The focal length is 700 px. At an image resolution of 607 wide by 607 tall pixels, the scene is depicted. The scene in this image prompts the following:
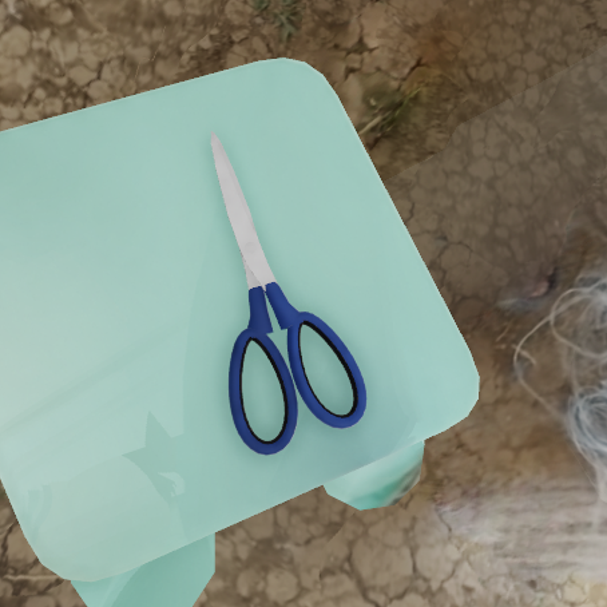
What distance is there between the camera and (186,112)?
0.381m

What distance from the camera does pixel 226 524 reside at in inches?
13.86

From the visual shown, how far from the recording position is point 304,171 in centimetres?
38.5

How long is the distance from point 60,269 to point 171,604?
0.184m

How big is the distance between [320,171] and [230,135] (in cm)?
5.3

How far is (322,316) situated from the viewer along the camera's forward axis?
371mm

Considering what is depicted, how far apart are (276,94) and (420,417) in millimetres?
196

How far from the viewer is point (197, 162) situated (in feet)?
1.236

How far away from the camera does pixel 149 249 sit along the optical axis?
0.364 meters

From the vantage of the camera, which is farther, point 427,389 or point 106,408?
point 427,389

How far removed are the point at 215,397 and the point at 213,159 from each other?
5.04 inches

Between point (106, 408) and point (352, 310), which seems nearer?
point (106, 408)

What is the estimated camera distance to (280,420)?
0.358 meters

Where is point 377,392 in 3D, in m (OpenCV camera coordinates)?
(0.039, 0.047, 0.368)

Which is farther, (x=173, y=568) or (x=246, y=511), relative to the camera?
(x=173, y=568)

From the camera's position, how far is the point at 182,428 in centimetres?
35.0

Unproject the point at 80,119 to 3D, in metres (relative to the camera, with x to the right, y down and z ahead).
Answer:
(-0.118, -0.098, 0.372)
